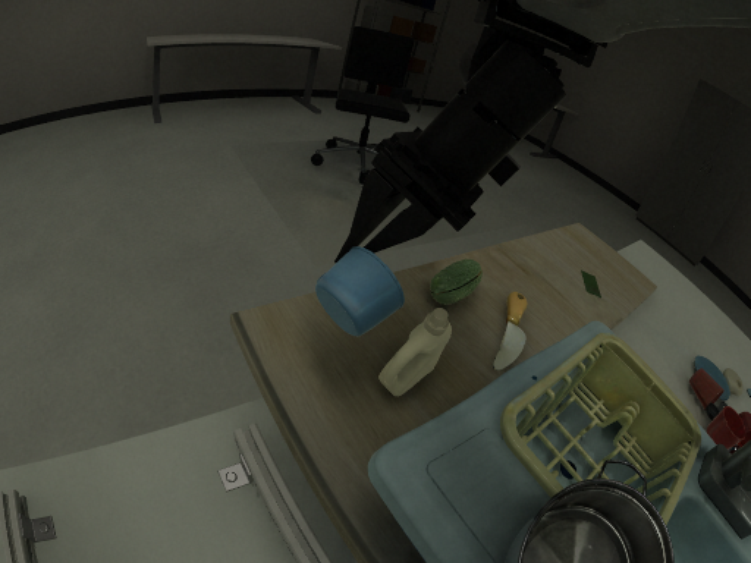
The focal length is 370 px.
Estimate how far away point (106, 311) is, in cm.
114.4
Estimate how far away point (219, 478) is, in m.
0.231
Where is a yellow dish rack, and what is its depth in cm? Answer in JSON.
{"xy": [653, 402], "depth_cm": 24.2}
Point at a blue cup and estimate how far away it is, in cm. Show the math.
Position in the image: (370, 289)
Endpoints: (334, 264), (384, 320)
Apparent span = sqrt((384 - 334)**2 + (320 - 264)**2) = 75 px
Physical span ~ 5.3 cm
Distance = focal length * physical span / apparent span = 370 * 5.3 / 75 = 26.1 cm
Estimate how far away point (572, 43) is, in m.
0.194
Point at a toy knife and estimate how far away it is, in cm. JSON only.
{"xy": [514, 310], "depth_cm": 41.9}
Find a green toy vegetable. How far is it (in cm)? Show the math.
Position in the image: (448, 289)
Endpoints: (447, 267), (466, 296)
Apparent span = sqrt((466 - 447)**2 + (296 - 267)**2) = 35 px
Physical span ~ 3.9 cm
Distance = focal length * physical span / apparent span = 370 * 3.9 / 35 = 41.2 cm
